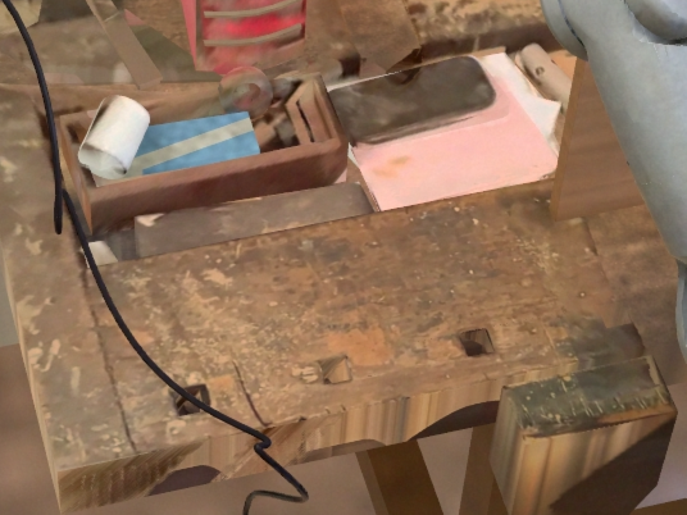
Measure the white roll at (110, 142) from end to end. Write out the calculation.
Actual size ~ 8.5 cm
Endpoints: (96, 175), (131, 99)
Size in pixels = sqrt((131 - 96)**2 + (175 - 99)**2) = 84 px
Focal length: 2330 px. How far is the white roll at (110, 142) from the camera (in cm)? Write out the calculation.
Distance from the camera = focal length * actual size / size in pixels = 2330 * 8.5 / 84 = 235.8 cm
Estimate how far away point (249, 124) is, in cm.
240.3
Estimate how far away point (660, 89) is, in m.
1.709
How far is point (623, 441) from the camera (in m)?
2.225
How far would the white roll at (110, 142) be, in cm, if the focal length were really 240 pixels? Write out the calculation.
Distance from the camera = focal length * actual size / size in pixels = 240 * 8.5 / 84 = 24.3 cm
